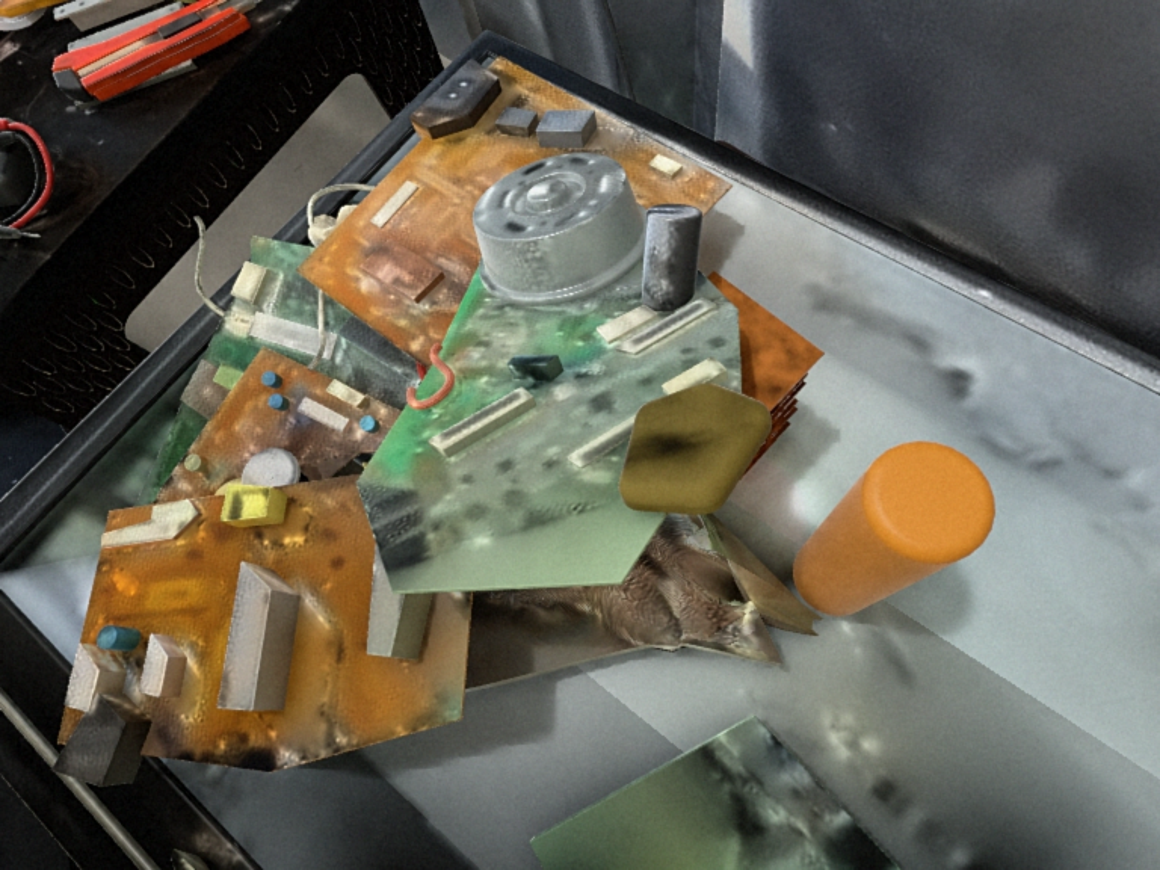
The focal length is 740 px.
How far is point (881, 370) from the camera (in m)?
0.399
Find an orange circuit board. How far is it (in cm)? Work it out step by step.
Pixel: (265, 674)
Edge pixels: (244, 484), (270, 771)
Apparent size = sqrt((270 - 244)^2 + (771 - 484)^2) = 288 px
True size ≈ 11.4 cm
Distance from the camera = focal length * true size / apparent size = 740 * 11.4 / 288 = 29.3 cm
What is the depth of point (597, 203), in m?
0.313
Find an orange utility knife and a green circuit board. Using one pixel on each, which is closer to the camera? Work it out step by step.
Orange utility knife: pixel (136, 65), depth ≈ 54.7 cm
Green circuit board: pixel (538, 419), depth ≈ 27.8 cm
Depths: 27.8 < 54.7
Answer: green circuit board
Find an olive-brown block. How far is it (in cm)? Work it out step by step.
Pixel: (683, 452)
Edge pixels: (630, 436), (748, 465)
Apparent size = sqrt((748 - 630)^2 + (465 - 436)^2) = 122 px
True size ≈ 4.0 cm
Distance from the camera = focal length * true size / apparent size = 740 * 4.0 / 122 = 24.3 cm
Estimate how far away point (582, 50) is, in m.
0.532
